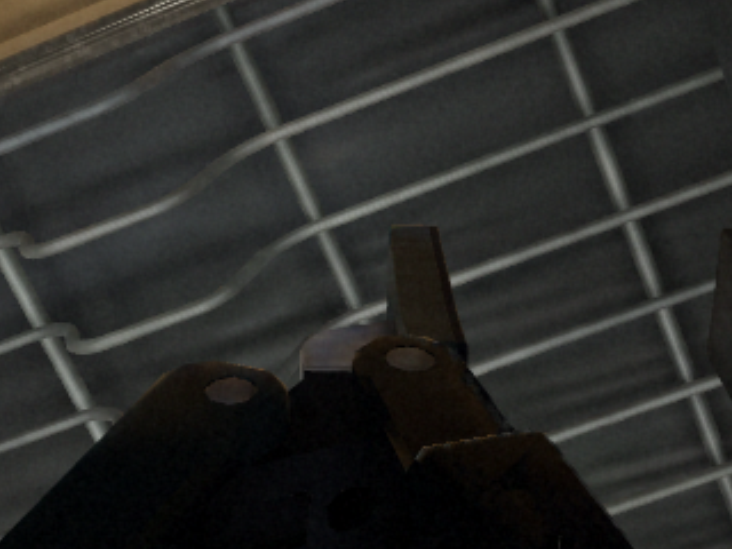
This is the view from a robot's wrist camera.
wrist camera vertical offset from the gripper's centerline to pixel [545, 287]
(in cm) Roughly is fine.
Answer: 8 centimetres down.
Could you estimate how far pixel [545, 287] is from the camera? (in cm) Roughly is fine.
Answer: 36 centimetres.
